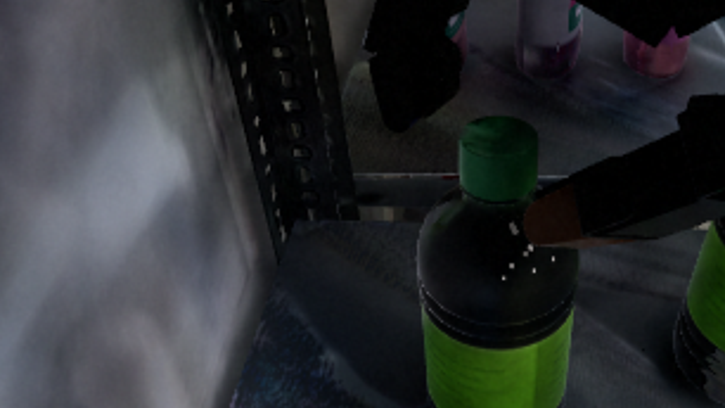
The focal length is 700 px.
distance camera to pixel (259, 36) (mm) = 428
d(the black bottle located at (479, 328), pixel (638, 247)) (mm) = 230
the black bottle located at (479, 328) distance from lens (mm) = 282
sensor-to-pixel (306, 321) distance (mm) = 452
pixel (280, 138) depth value (mm) = 478
depth of pixel (283, 311) (mm) = 461
